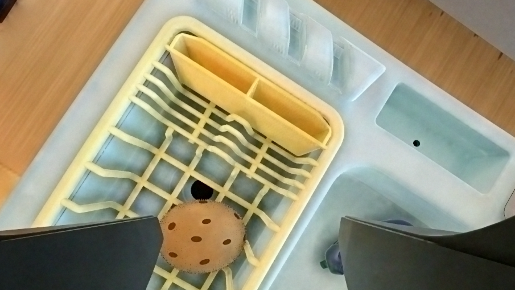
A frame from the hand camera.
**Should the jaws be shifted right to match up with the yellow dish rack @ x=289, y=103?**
yes

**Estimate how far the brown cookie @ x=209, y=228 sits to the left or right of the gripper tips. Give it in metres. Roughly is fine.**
It's 0.04 m left.

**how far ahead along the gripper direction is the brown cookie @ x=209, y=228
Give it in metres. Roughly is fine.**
About 0.08 m along the axis.

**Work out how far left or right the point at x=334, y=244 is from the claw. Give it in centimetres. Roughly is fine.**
That's 5 cm right.

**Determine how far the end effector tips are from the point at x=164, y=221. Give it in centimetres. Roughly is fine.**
Estimated at 13 cm.

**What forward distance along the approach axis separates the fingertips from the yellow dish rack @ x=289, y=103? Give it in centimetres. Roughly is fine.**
Still 12 cm.

